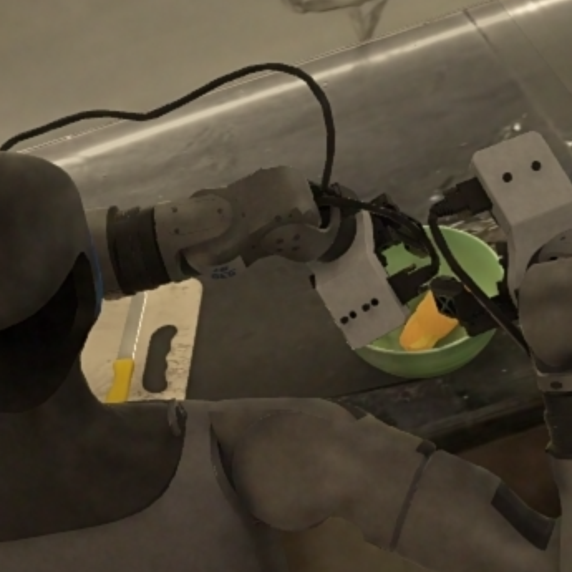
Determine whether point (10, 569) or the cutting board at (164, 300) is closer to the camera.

point (10, 569)

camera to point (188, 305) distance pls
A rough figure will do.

112 centimetres

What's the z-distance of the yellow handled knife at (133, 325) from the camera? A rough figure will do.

111 centimetres

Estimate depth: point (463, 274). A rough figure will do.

71 centimetres

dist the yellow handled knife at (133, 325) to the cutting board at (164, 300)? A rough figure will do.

4 centimetres

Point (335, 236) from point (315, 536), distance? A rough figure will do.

106 centimetres

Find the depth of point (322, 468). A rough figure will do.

66 centimetres

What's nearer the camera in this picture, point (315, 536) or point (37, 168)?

point (37, 168)

